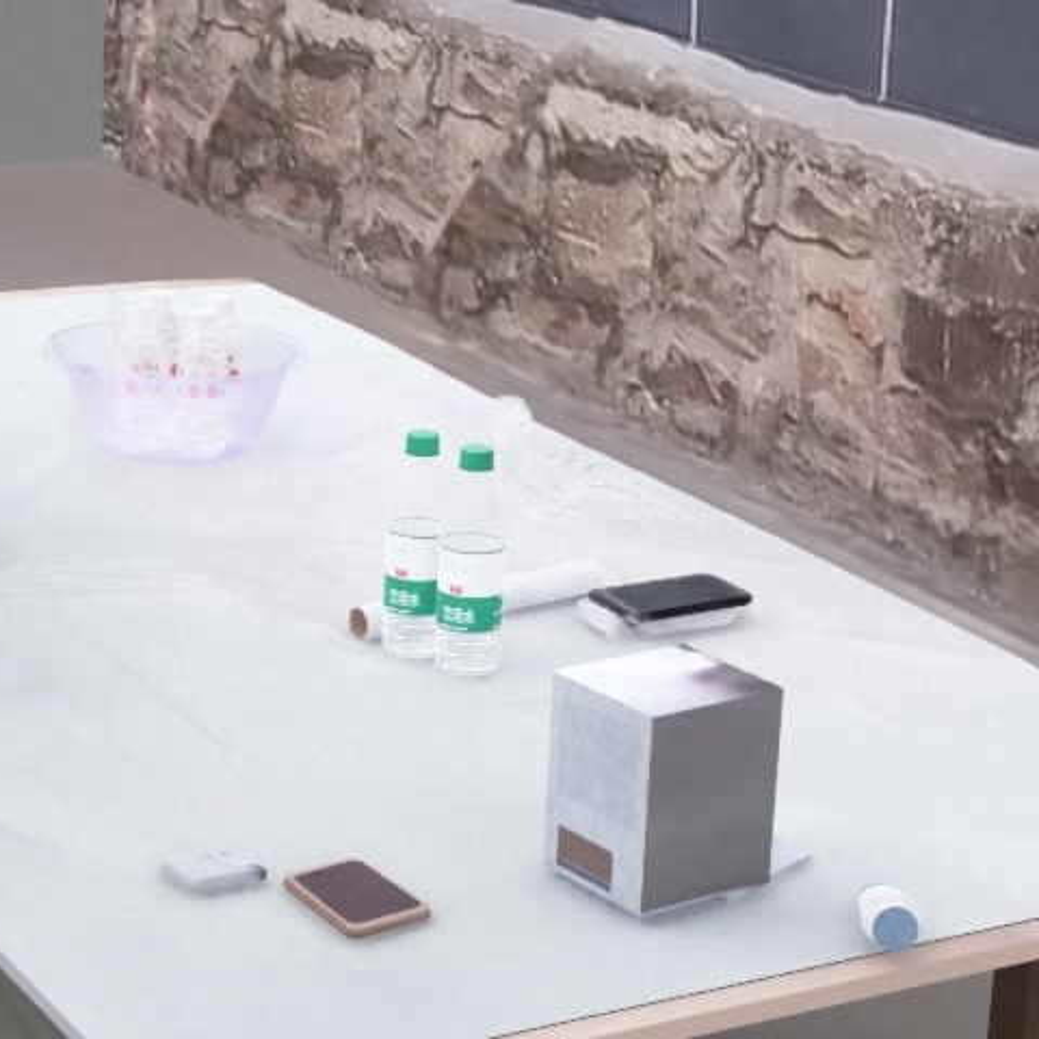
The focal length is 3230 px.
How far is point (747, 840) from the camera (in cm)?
261.5
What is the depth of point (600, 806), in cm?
258.8
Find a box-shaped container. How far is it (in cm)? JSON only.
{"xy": [635, 784], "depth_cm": 254.7}
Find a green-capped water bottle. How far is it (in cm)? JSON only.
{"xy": [464, 596], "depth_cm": 309.0}
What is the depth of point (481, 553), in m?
3.078
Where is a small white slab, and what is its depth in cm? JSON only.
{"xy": [226, 873], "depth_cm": 260.3}
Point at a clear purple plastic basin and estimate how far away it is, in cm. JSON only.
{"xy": [139, 425], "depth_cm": 375.5}
